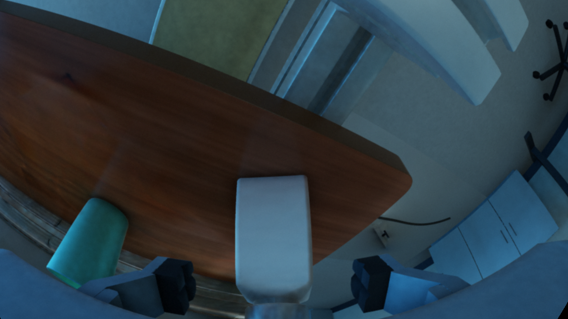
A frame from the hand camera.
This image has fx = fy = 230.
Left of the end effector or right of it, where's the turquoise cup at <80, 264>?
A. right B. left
B
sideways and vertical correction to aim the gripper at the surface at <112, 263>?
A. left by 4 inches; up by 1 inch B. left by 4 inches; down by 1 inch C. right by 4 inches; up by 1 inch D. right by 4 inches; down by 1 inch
B
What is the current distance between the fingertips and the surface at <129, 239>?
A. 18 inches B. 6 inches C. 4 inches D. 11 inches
B
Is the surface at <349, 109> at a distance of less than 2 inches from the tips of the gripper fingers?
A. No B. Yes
A
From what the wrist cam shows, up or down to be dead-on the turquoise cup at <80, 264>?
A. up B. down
B
